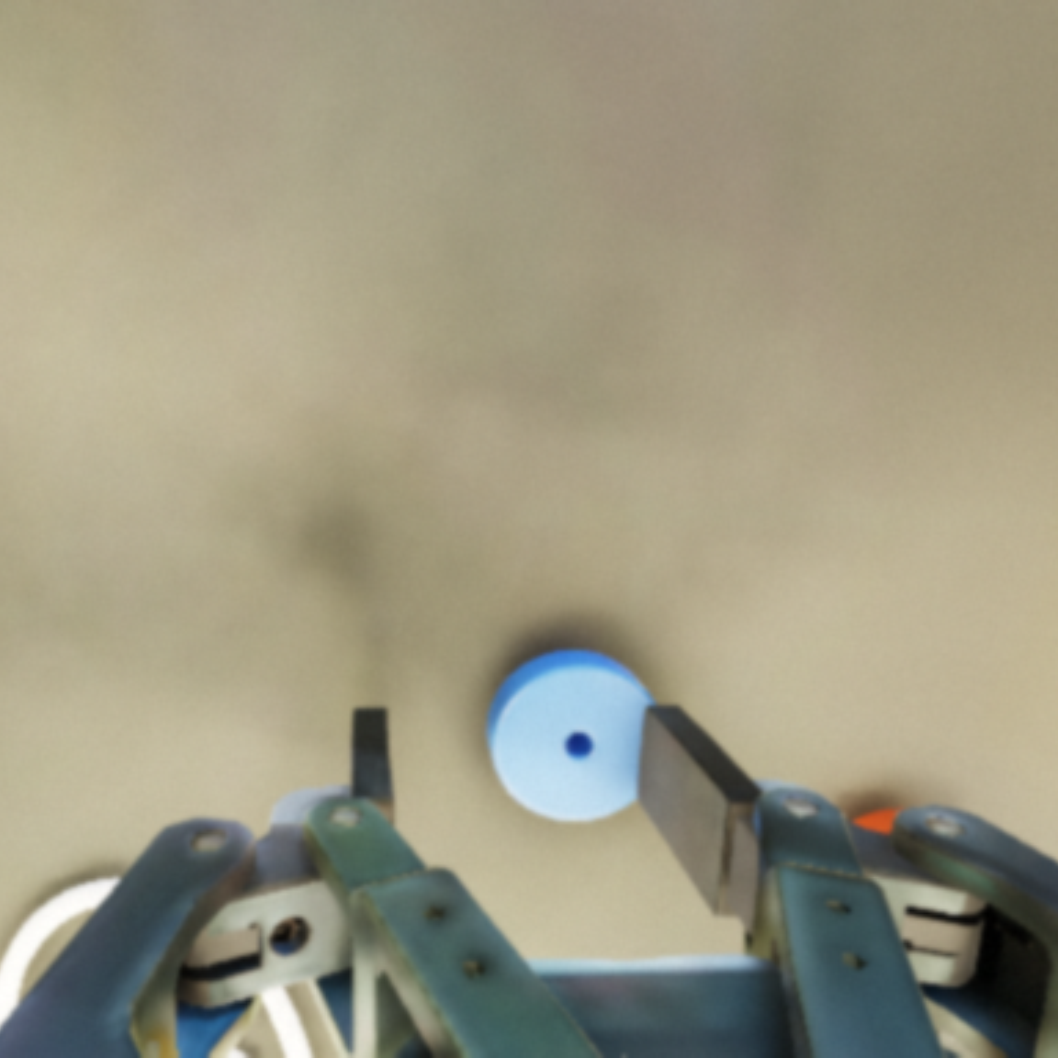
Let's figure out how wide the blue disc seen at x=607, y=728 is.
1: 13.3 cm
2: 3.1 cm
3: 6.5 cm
2
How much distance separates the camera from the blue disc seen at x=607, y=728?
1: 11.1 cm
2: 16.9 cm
2
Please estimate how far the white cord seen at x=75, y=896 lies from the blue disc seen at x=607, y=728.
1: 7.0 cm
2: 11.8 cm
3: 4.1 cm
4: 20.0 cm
2
